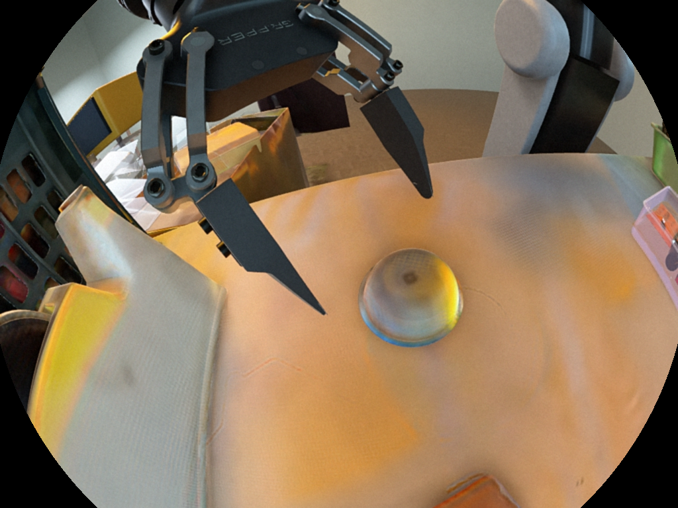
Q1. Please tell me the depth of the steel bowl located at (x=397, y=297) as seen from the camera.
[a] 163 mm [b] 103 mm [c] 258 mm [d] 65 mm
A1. b

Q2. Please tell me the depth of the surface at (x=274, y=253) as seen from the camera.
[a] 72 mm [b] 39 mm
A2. a

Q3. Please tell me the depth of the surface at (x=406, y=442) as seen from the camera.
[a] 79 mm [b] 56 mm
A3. a

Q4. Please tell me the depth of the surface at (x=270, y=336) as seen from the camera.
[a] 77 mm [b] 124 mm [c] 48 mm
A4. b

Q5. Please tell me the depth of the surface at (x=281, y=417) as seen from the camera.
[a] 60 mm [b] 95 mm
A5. b

